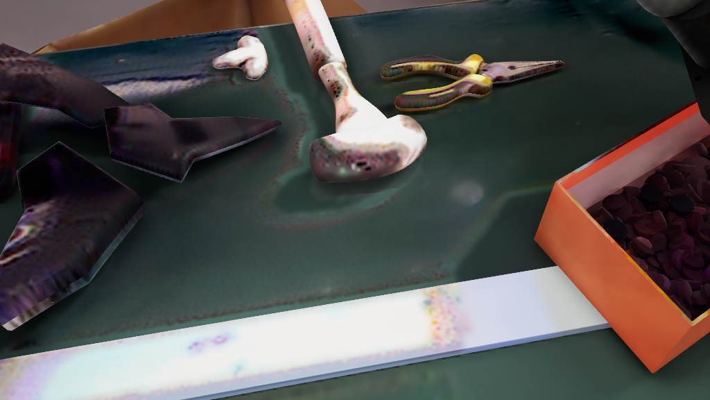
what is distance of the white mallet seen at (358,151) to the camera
roughly 49.2 cm
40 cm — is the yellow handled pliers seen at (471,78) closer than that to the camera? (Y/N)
N
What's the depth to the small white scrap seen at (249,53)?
roughly 58.8 cm
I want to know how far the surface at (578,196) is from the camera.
roughly 47.5 cm
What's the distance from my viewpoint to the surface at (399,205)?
roughly 50.5 cm
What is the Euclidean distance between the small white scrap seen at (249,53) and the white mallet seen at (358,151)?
roughly 15.8 cm
